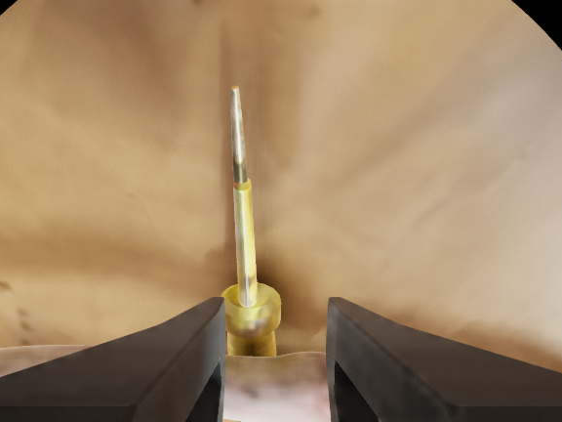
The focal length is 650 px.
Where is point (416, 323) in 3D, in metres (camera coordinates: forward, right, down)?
(0.166, 0.034, 0.029)

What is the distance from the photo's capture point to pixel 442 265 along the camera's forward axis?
15.4 cm

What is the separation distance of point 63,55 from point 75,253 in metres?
0.06

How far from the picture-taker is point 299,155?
0.15m

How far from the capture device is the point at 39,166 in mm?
169

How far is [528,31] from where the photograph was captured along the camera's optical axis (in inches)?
4.68

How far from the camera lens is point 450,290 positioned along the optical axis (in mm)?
157

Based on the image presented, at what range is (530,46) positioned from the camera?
0.395 ft

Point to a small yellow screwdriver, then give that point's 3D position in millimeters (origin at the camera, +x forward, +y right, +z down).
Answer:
(258, 334), at (164, -6, 31)

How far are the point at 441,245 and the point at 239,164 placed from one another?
51mm

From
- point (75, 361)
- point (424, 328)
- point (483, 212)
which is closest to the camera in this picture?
point (75, 361)

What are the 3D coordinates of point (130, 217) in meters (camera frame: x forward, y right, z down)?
(0.171, -0.040, 0.002)

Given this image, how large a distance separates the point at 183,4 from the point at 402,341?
8.4cm

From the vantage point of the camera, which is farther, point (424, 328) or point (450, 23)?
point (424, 328)

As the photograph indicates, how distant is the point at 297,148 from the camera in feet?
0.48

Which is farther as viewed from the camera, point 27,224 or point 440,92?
point 27,224

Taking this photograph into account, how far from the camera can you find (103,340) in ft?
0.67
